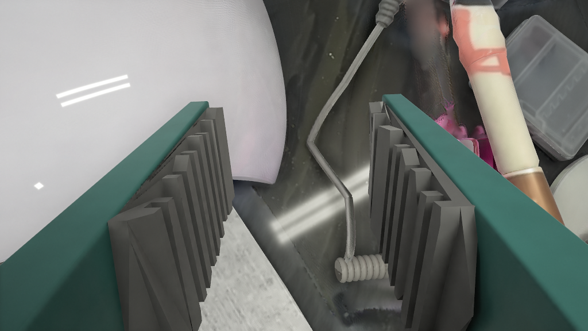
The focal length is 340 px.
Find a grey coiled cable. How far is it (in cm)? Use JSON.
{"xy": [361, 272], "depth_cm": 14.9}
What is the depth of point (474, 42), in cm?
15.8
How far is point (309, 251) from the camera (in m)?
0.164
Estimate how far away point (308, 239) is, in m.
0.165
